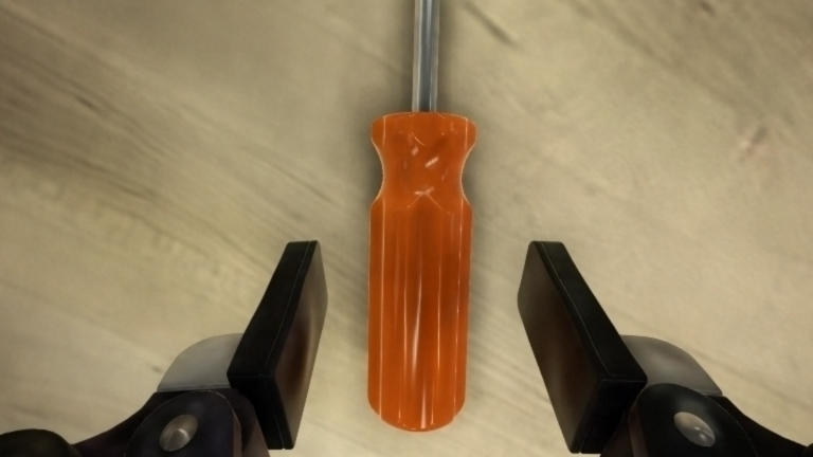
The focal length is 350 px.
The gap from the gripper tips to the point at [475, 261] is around 3.8 centimetres.
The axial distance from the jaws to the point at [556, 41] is 5.4 centimetres.
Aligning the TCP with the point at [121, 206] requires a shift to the left.
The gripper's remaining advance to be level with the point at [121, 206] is 3.2 centimetres.
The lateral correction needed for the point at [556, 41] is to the right.
